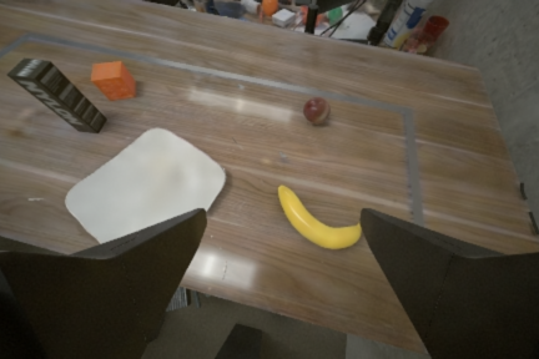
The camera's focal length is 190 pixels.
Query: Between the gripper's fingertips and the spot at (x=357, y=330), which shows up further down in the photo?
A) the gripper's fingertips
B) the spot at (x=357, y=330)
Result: B)
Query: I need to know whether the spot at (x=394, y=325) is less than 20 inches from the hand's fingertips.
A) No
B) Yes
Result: B)
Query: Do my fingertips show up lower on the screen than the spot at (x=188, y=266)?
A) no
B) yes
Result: A)
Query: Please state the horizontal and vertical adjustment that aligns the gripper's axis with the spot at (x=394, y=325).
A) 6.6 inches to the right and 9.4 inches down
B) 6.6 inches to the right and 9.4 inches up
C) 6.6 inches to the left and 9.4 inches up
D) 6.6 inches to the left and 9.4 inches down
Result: A)
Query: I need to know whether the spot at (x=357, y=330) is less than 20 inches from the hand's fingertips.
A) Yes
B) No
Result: A)
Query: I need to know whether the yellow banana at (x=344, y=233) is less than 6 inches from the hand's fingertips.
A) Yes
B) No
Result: B)
